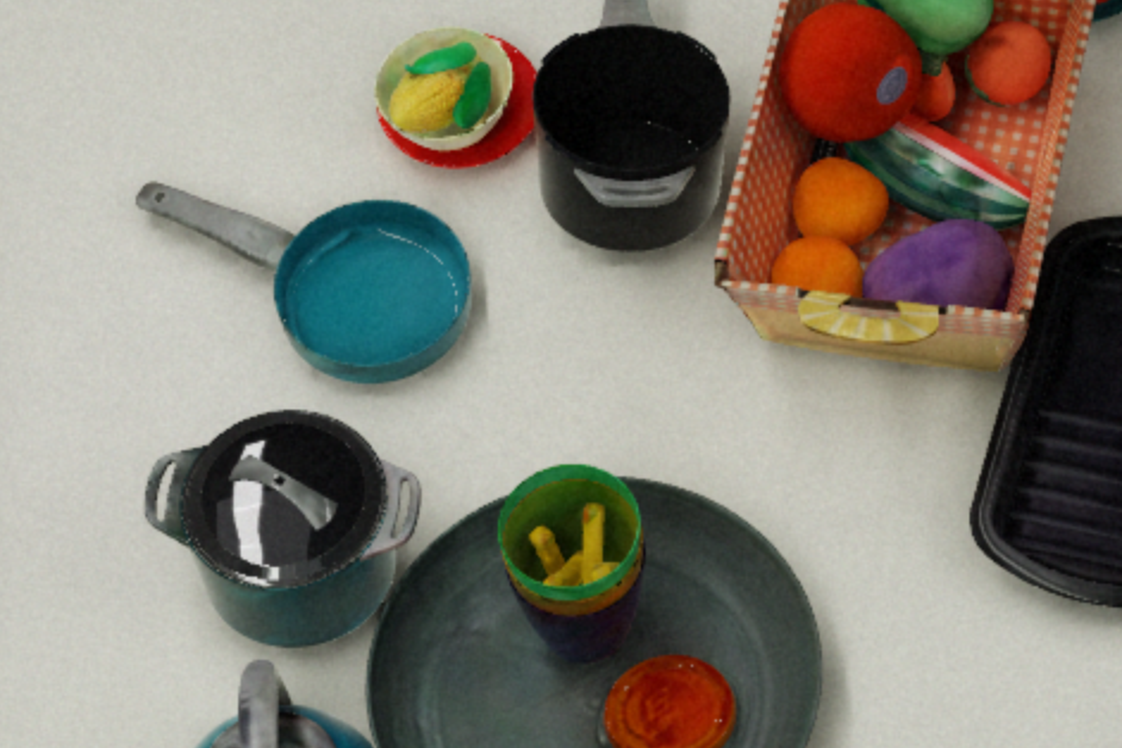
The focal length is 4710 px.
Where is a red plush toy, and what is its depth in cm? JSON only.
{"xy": [851, 89], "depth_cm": 271.1}
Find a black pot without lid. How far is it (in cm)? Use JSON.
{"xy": [613, 160], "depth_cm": 279.9}
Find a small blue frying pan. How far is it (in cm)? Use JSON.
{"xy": [375, 279], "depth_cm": 275.2}
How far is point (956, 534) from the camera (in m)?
2.674
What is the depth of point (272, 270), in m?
2.740
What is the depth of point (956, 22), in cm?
274.1
